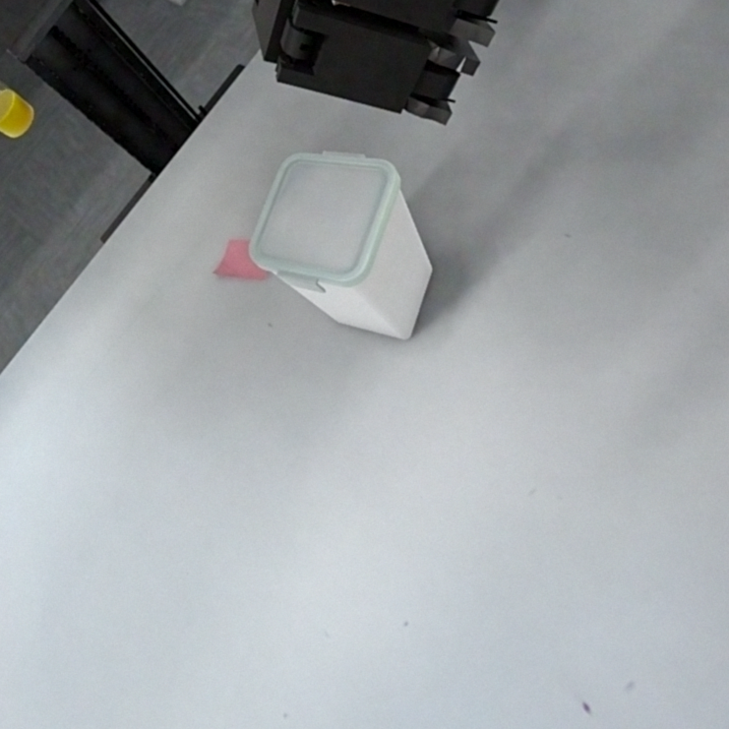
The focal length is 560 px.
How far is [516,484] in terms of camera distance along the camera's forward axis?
508mm

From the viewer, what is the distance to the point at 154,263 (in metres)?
0.678

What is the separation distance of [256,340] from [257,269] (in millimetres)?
86

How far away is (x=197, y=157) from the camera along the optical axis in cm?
69.9

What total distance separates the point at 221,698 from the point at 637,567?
366mm

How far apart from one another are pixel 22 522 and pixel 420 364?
1.681 ft

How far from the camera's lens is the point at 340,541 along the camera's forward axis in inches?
21.09

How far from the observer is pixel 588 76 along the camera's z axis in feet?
1.872

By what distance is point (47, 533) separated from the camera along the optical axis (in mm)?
629

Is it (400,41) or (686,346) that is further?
(686,346)

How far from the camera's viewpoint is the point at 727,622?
0.455m

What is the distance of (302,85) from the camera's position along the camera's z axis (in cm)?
18.7

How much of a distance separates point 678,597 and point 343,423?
0.275 metres

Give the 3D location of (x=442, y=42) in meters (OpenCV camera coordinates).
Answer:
(0.026, -0.115, 0.195)

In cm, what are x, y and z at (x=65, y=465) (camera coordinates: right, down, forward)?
(-36.5, 12.2, 64.4)

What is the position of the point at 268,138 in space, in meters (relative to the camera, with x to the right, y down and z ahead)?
(-0.124, -0.288, 0.671)

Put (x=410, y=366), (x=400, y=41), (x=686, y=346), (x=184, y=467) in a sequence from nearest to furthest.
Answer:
(x=400, y=41), (x=686, y=346), (x=410, y=366), (x=184, y=467)

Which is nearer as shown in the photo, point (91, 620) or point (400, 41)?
point (400, 41)

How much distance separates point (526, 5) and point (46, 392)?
73.2 centimetres

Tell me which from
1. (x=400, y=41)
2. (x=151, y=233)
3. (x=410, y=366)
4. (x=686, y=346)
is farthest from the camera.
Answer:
(x=151, y=233)

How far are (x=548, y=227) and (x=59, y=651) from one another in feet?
2.163

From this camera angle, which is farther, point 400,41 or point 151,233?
point 151,233

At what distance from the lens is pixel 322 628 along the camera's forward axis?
524 millimetres
